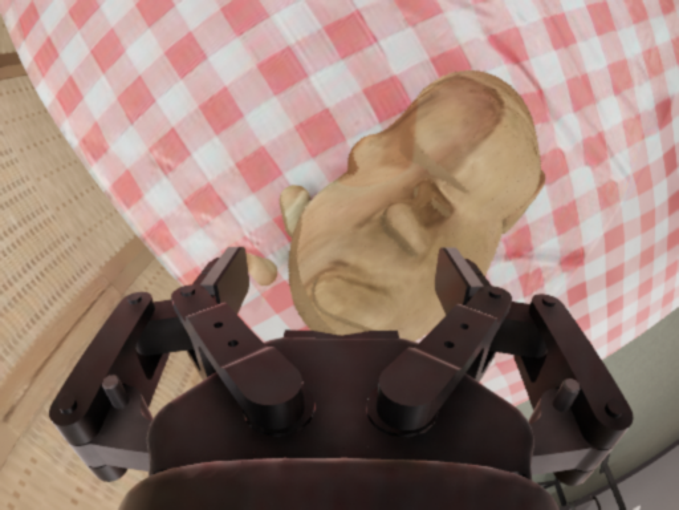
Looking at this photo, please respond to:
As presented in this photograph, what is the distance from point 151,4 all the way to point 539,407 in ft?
1.22

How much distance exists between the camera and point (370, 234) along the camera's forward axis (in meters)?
0.20

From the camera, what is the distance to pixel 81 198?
47.7 centimetres

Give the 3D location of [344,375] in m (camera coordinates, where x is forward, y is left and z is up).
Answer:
(0.074, -0.001, -0.027)

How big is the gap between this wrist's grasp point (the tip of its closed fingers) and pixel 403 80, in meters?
0.18

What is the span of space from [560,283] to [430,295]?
25.3 centimetres

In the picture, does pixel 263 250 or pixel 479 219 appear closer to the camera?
pixel 479 219

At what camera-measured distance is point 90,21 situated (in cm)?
21.3

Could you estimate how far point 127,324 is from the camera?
0.09 metres

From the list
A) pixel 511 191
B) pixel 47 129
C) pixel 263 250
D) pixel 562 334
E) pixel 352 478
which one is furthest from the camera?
pixel 47 129

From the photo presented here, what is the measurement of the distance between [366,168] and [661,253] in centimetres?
45.2

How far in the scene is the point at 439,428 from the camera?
5.9 cm

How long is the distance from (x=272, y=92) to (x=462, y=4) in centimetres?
18.0

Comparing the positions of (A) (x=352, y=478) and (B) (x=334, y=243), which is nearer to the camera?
(A) (x=352, y=478)

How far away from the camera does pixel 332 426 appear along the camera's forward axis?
6.0cm

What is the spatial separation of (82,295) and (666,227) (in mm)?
847

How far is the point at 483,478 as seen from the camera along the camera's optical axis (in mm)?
27

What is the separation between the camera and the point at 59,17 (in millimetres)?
204

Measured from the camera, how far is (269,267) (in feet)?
0.95

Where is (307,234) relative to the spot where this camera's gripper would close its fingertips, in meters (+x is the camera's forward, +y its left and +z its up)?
(0.072, 0.023, 0.016)

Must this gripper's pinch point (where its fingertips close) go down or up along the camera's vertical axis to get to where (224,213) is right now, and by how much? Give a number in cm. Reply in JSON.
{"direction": "up", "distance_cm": 4.3}

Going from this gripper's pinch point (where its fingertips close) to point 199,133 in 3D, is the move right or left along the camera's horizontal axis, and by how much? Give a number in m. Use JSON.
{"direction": "left", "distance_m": 0.128}

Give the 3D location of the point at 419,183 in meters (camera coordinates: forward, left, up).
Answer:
(0.188, -0.046, 0.041)

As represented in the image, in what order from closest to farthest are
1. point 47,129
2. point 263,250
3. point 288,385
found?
point 288,385, point 263,250, point 47,129

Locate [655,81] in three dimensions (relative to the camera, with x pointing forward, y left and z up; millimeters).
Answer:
(221, -348, 191)

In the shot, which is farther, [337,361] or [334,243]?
[334,243]

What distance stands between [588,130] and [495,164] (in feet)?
0.65
